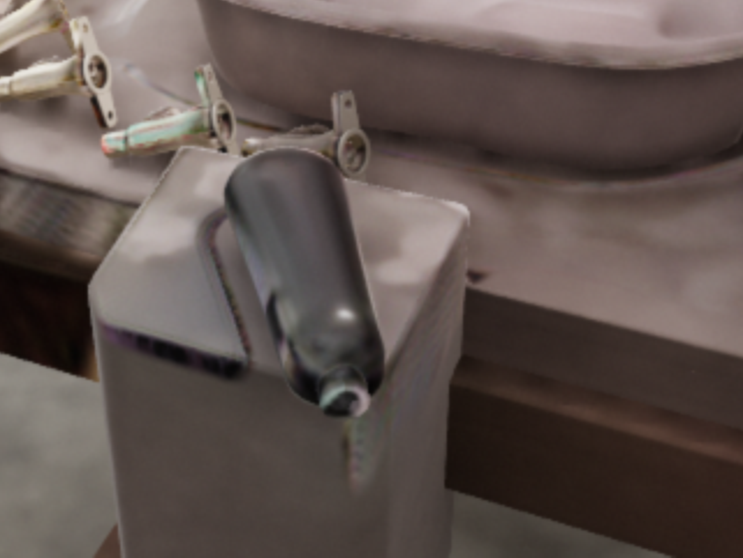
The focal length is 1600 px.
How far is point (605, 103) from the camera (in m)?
0.45
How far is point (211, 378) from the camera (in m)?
0.39
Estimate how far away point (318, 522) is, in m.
0.40
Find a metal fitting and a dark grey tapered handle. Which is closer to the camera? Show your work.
Metal fitting: at (177, 128), depth ≈ 47.8 cm
Dark grey tapered handle: at (341, 378), depth ≈ 34.4 cm
Compare the depths: 34.4 < 47.8
Answer: dark grey tapered handle
